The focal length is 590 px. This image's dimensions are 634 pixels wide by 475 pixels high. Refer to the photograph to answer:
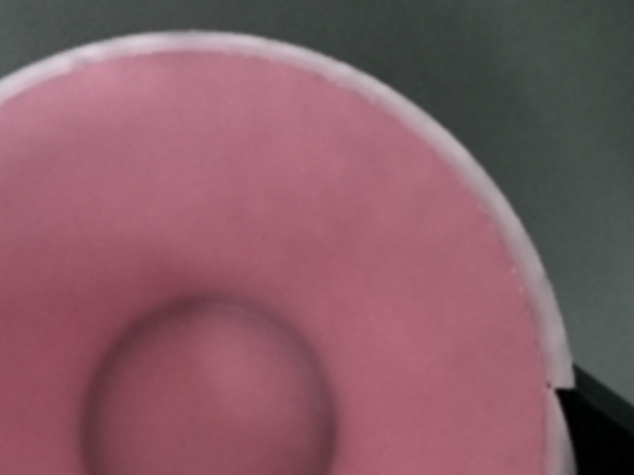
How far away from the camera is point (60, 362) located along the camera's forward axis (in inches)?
4.45

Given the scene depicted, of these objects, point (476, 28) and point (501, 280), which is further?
point (476, 28)

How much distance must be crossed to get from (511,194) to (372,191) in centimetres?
56.6

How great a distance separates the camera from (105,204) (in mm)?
95

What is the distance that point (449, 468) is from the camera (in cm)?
7.7

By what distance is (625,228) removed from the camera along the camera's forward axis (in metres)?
0.747

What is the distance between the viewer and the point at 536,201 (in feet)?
2.114

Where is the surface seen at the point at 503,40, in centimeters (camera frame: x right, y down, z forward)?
(17.1, -18.4, 56.5)

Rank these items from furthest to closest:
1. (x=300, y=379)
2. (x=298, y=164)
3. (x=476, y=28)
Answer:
(x=476, y=28), (x=300, y=379), (x=298, y=164)

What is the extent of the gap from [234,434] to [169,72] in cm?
8.5

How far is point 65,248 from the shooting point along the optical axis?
9.7cm

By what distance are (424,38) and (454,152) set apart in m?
0.475

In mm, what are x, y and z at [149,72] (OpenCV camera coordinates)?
(-22, -22, 75)

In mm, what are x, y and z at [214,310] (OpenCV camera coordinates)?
(-25, 17, 141)

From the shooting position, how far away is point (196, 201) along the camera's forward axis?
105mm

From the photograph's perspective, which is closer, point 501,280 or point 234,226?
point 501,280

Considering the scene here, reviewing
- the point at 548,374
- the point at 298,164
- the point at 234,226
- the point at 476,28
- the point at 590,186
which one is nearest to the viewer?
the point at 548,374

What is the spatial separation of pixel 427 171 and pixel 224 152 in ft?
0.110

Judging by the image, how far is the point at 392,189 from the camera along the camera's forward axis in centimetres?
8.1

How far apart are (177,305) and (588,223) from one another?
25.67 inches

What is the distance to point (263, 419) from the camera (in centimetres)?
13.4

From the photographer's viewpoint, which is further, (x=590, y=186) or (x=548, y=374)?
(x=590, y=186)
